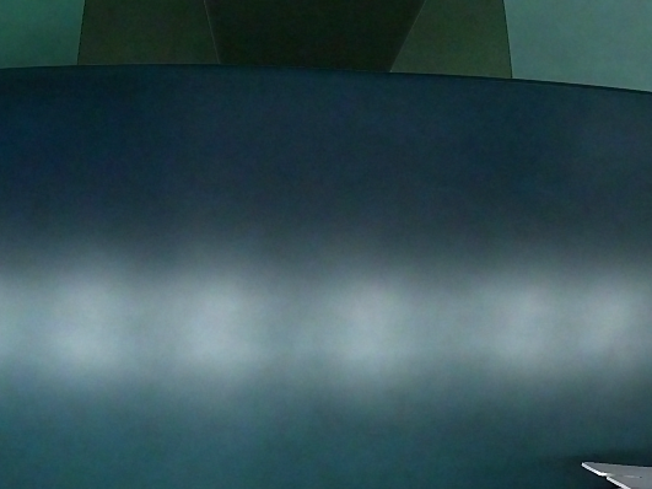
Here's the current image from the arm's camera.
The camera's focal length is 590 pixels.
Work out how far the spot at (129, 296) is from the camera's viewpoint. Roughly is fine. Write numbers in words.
twenty-one centimetres
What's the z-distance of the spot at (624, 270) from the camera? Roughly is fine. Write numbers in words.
twenty-three centimetres
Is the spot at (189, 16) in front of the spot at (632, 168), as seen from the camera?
nope
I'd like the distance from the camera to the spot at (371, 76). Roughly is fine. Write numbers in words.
twenty-two centimetres
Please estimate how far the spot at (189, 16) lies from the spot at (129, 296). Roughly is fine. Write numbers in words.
fifty-six centimetres
